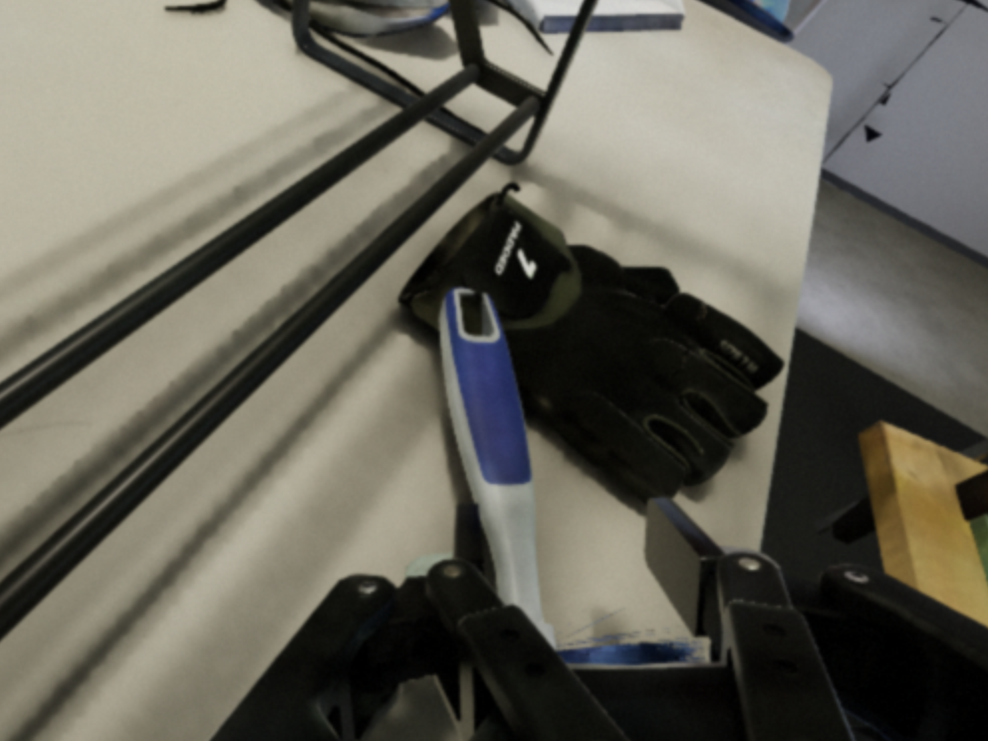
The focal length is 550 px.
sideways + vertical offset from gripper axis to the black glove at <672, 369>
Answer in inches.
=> right: 2.5 inches; up: 1.4 inches
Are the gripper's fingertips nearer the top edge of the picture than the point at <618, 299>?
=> no
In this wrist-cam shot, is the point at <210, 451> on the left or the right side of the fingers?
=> left
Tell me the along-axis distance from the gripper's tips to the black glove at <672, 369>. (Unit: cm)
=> 8.4 centimetres
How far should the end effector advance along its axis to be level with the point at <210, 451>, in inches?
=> 1.1 inches
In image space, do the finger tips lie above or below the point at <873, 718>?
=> above
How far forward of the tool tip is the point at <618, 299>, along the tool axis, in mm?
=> 123 millimetres
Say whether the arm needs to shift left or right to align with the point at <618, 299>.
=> right
